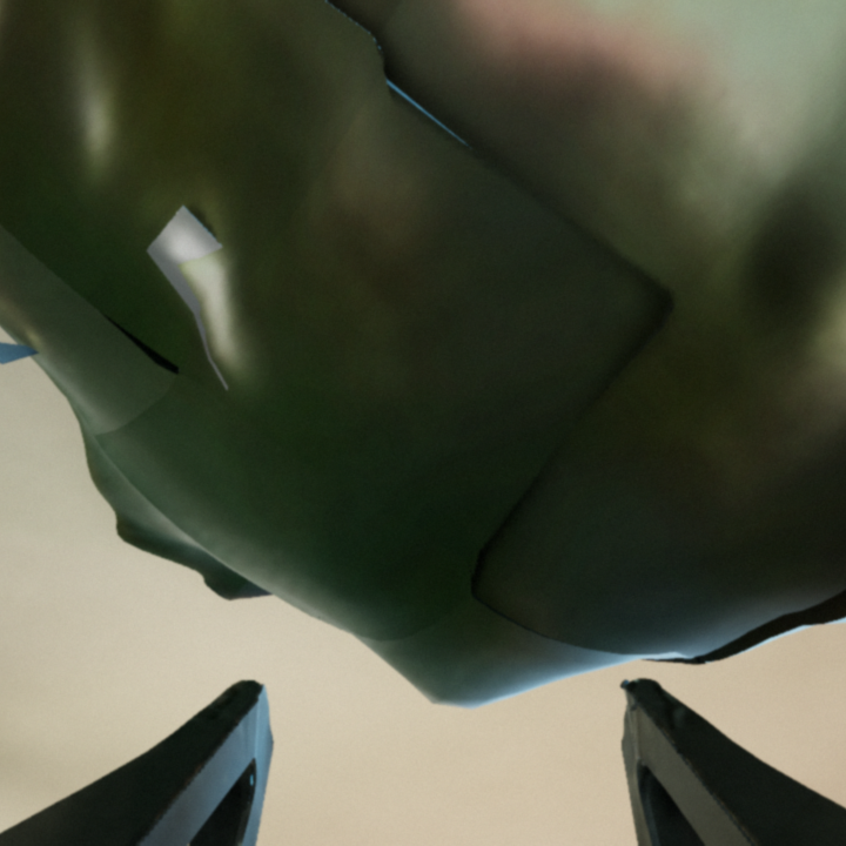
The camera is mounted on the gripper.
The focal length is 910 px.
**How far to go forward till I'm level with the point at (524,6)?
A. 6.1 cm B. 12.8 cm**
A.

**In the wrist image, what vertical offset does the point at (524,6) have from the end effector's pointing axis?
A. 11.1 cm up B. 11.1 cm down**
A.

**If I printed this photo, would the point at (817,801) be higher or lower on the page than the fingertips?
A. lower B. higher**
A.

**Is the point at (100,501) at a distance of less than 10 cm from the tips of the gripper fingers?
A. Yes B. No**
B.

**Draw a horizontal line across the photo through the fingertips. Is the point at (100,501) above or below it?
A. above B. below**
A.

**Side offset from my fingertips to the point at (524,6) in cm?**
1.4 cm to the right

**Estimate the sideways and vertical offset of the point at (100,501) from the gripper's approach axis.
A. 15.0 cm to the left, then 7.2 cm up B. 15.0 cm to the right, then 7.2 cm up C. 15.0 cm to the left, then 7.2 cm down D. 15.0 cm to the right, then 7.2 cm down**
C.

